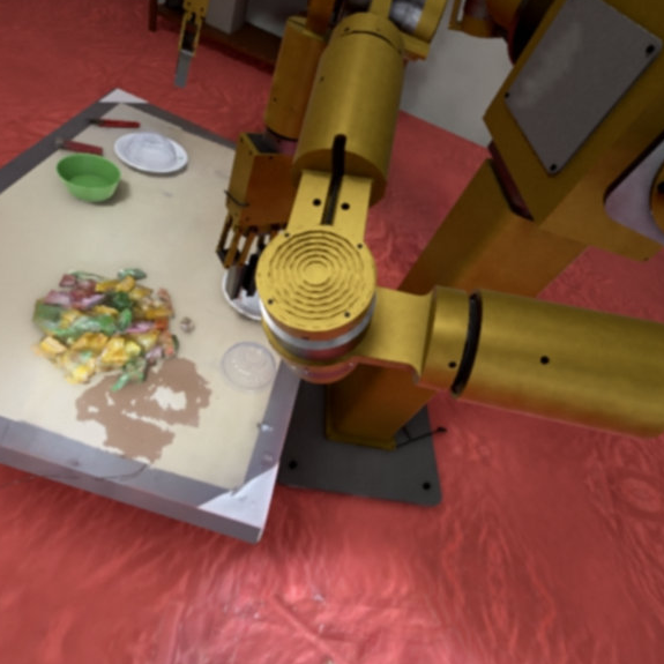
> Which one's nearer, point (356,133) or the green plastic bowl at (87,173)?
point (356,133)
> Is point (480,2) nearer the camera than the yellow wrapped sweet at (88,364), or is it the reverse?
yellow wrapped sweet at (88,364)
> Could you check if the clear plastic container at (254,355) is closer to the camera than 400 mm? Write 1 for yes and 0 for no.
0
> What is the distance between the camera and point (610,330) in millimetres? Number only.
285
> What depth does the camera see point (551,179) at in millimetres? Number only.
547
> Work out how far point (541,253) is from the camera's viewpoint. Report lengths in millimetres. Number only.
677
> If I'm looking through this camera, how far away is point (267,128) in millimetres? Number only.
436
